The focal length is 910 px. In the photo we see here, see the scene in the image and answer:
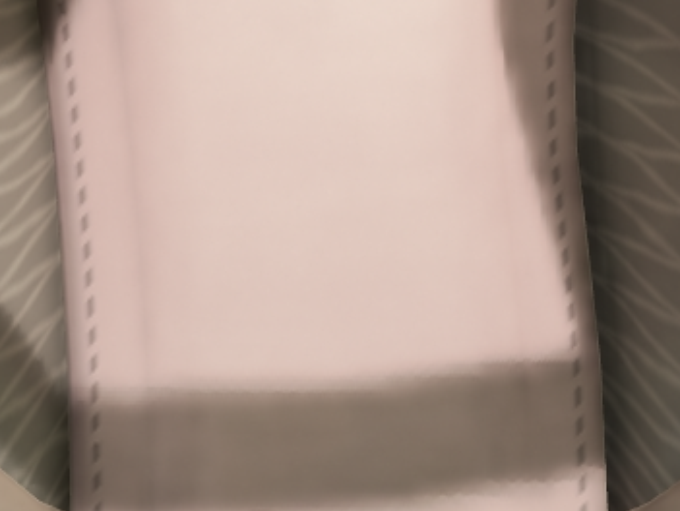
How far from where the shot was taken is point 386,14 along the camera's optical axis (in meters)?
0.104

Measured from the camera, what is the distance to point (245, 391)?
10.2 cm

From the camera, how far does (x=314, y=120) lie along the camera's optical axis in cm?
10.3

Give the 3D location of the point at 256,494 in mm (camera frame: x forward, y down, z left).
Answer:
(103, 27, 10)

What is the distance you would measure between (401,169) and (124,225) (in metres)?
0.032

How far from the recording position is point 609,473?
0.367 feet

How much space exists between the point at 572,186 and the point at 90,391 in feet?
0.200

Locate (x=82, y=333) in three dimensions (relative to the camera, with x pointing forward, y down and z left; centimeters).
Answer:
(10.3, 0.9, 3.0)

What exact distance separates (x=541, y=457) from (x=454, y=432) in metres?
0.011

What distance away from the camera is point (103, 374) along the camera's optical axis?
0.338ft

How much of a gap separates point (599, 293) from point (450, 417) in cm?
2.4

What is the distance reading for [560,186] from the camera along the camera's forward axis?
10.8 cm

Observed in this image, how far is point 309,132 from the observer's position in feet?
0.337

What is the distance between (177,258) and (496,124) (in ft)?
0.131

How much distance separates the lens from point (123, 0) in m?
0.102

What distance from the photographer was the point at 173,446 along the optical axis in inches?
4.02

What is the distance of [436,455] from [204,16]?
0.056 m

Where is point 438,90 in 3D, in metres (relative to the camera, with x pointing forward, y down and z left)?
(0.104, -0.019, -0.011)
